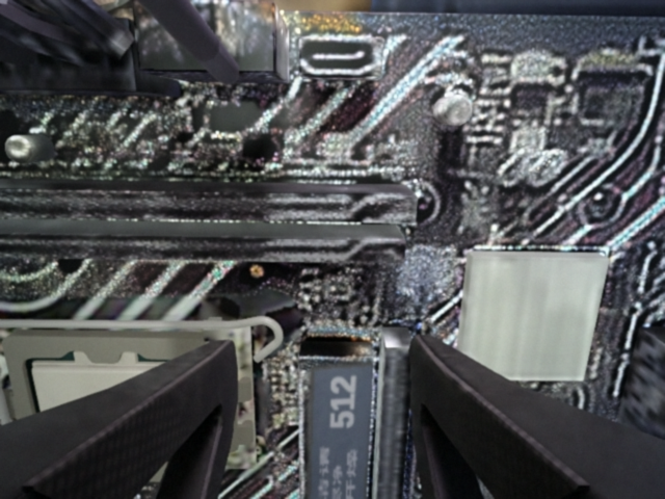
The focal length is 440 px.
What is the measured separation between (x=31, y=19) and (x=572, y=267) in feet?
0.397

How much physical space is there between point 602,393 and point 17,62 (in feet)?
0.520

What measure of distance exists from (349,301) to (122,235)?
5.7cm

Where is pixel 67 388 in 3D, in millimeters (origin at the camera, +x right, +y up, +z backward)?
(-71, -37, -116)

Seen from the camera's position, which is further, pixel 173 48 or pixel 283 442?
pixel 283 442

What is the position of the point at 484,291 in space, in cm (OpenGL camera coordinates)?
(3.9, -1.1, -11.0)

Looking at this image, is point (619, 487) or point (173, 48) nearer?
point (619, 487)

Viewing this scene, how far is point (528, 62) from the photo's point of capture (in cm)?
9.9

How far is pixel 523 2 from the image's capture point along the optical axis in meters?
0.102

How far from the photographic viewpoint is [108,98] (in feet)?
0.330

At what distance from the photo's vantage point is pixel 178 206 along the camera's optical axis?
0.094m

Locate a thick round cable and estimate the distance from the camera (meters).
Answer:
(184,21), 0.058 meters

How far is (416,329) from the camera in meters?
0.118

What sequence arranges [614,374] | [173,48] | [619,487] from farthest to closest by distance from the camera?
[614,374] > [173,48] > [619,487]

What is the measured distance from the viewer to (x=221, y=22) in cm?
7.4

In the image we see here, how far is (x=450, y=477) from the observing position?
7.5cm

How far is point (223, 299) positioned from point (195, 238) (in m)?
0.025

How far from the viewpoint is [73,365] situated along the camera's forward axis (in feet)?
0.379
